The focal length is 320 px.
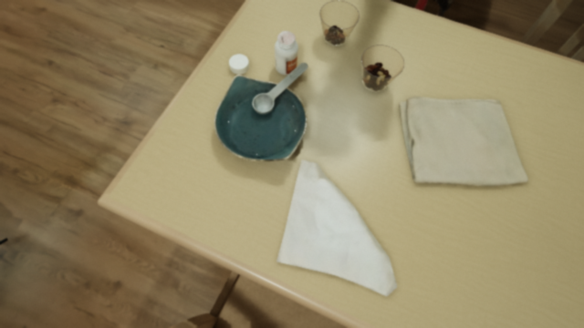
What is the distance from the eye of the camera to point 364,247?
56.4 cm

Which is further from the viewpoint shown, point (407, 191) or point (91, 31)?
point (91, 31)

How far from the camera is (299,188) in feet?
1.980

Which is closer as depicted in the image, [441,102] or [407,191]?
[407,191]

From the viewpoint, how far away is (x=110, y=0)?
1.872 meters

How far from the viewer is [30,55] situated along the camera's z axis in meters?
1.695

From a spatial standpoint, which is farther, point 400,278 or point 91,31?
point 91,31

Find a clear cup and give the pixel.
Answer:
[338, 9]

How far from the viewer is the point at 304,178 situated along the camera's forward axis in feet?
1.995

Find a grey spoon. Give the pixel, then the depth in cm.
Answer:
[265, 103], 67.1 cm

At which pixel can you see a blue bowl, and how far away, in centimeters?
(261,135), 64.4 centimeters

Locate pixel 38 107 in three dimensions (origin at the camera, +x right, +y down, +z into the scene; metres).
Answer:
(-1.238, -0.279, 1.565)

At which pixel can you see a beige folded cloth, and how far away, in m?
[453,143], 0.644 m

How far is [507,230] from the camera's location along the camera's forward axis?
0.589 m

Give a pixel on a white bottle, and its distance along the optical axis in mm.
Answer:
(284, 49), 660 mm

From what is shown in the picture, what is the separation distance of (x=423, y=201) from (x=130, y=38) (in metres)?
1.784

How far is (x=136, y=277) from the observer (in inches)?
49.52

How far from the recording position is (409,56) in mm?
753

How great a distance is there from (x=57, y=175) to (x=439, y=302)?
157.4cm

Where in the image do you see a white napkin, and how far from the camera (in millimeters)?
(313,219), 583 millimeters

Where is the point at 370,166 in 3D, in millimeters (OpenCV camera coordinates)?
(157, 5, 636)

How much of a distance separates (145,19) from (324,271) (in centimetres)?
184.6

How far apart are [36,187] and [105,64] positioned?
0.701 m
